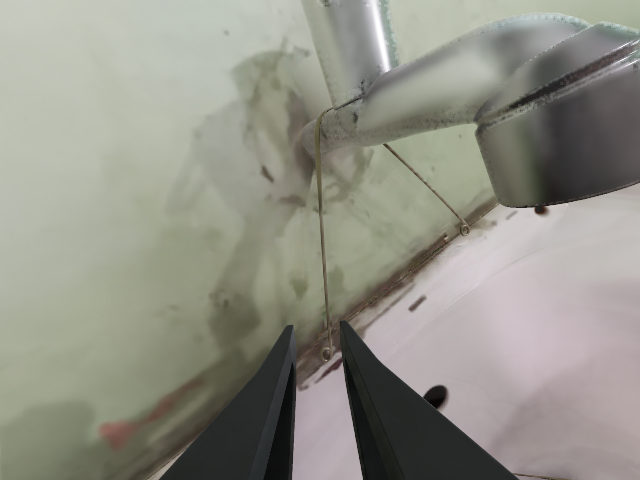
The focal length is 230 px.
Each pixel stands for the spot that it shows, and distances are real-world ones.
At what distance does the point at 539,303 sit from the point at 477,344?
0.170 ft

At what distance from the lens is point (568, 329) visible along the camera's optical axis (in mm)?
155

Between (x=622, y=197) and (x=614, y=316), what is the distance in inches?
3.47

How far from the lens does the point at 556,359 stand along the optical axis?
0.16 m

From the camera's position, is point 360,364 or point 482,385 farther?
point 482,385

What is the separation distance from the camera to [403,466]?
3.8 cm

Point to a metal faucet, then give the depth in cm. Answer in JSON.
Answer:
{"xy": [569, 101], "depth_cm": 3.1}

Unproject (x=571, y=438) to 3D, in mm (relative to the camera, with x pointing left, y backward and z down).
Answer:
(-184, -166, 145)

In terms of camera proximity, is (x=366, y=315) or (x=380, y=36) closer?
(x=380, y=36)

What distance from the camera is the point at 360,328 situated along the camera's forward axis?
153 mm

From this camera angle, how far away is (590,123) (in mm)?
31

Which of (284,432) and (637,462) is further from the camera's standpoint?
(637,462)

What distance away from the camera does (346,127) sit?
0.249 ft

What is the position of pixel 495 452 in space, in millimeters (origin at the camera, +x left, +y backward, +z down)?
(-136, -175, 164)

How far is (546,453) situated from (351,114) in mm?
275

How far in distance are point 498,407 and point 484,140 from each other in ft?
0.74

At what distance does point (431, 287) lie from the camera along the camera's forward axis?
16.1 centimetres

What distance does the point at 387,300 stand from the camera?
0.529 feet
